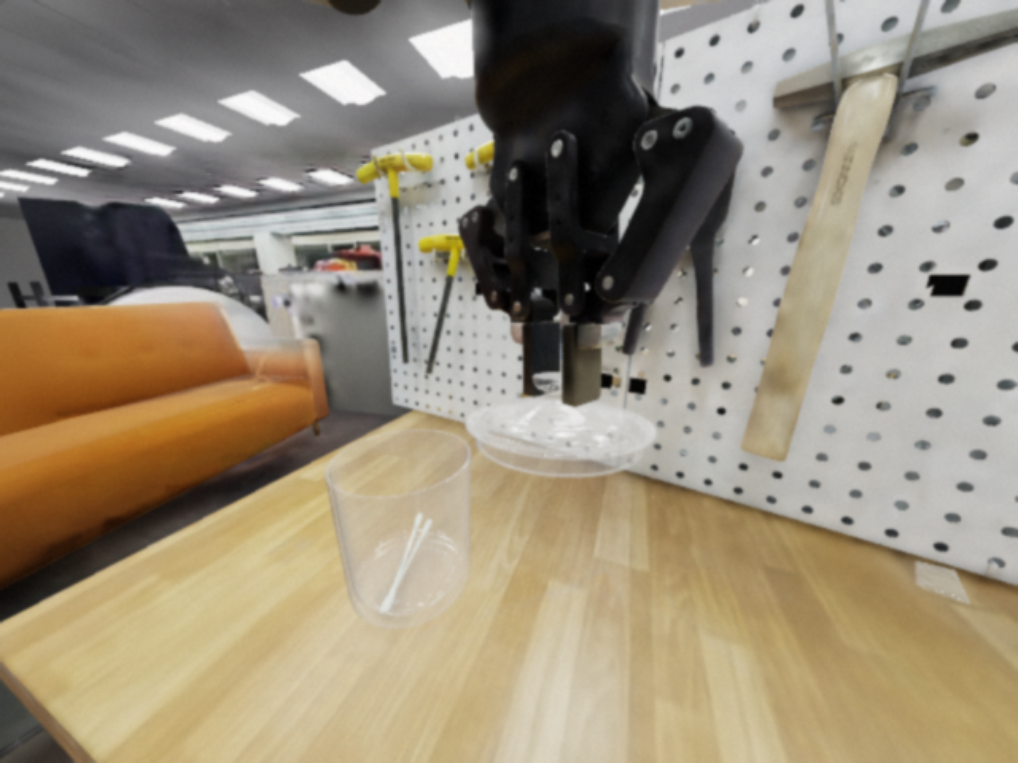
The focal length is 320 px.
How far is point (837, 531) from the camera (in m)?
0.28
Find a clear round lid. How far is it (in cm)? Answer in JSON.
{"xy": [552, 434], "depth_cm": 13.1}
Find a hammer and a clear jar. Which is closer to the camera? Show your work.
Hammer: at (796, 315), depth ≈ 22.1 cm
Clear jar: at (400, 491), depth ≈ 25.7 cm
Comparison: 22.1 < 25.7
Closer: hammer
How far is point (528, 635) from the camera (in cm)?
19.5
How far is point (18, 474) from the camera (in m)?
0.93
